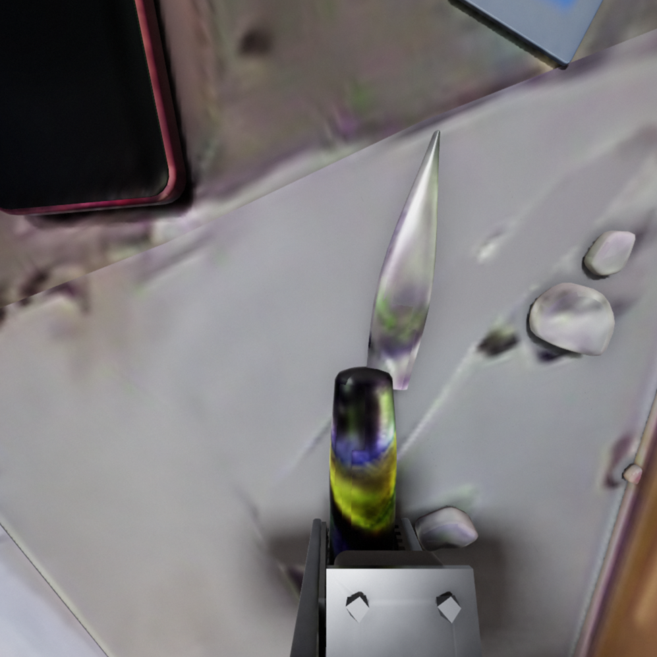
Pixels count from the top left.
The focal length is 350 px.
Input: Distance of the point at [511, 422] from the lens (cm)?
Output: About 17.9cm.
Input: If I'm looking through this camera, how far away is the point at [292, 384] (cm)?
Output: Roughly 17.3cm.
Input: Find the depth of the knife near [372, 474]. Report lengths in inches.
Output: It's 5.1in away.
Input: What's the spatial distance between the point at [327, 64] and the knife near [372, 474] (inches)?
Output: It's about 6.1in.
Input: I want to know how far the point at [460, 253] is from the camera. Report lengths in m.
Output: I'd say 0.154m.
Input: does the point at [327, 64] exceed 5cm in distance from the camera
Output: yep
